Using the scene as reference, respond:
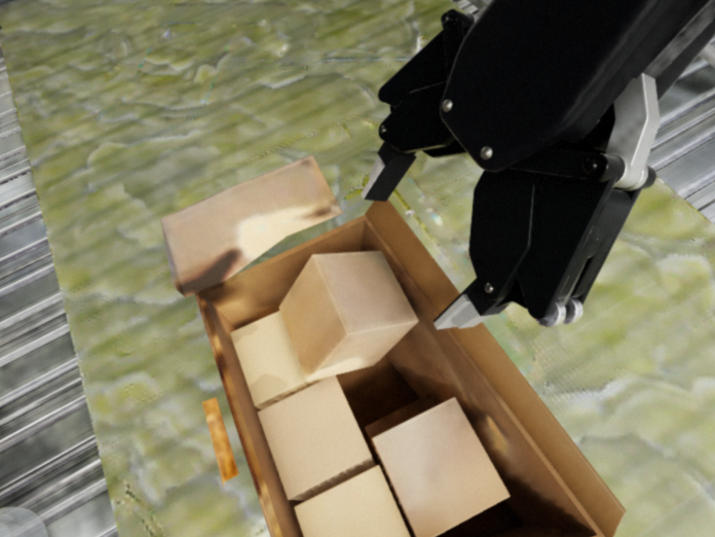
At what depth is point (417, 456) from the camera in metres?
0.273

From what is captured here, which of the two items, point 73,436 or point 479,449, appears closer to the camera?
point 479,449

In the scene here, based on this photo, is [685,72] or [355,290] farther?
[685,72]

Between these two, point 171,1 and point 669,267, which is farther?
point 171,1

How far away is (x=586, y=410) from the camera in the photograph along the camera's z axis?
0.388 meters

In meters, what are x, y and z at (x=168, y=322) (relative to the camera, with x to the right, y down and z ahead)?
(-0.187, 0.053, 0.450)

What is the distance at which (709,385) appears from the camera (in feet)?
1.280

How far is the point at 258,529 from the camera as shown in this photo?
36.4 cm

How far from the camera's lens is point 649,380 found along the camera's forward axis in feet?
1.297

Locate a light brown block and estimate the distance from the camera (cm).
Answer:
(333, 302), 26.6 cm

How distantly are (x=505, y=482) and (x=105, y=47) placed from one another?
0.747m

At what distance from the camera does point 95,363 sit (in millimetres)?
436

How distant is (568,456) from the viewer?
0.235 meters

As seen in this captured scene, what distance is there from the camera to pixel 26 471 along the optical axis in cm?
39.6

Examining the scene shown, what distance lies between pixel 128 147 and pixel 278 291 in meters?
0.353

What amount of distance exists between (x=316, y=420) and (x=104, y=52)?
2.110ft

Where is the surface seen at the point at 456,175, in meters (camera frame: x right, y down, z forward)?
(0.110, -0.103, 0.507)

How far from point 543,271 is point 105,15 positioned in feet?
2.610
